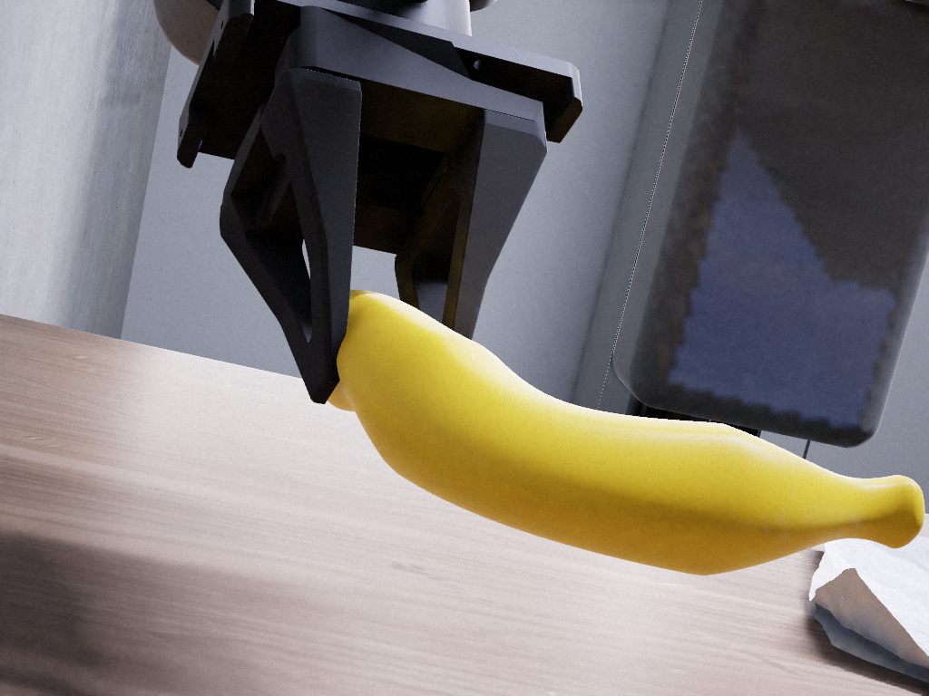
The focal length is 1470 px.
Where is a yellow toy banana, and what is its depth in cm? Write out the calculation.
Position in the image: (740, 520)
Opposite edges: (338, 372), (825, 542)
Size in pixels = √((825 − 338)² + (542 − 372)²) = 516 px
True size ≈ 11.6 cm
Depth = focal length × true size ÷ size in pixels = 1470 × 11.6 ÷ 516 = 33.0 cm
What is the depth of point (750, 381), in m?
0.921
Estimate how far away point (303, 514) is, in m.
0.522
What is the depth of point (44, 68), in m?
2.036
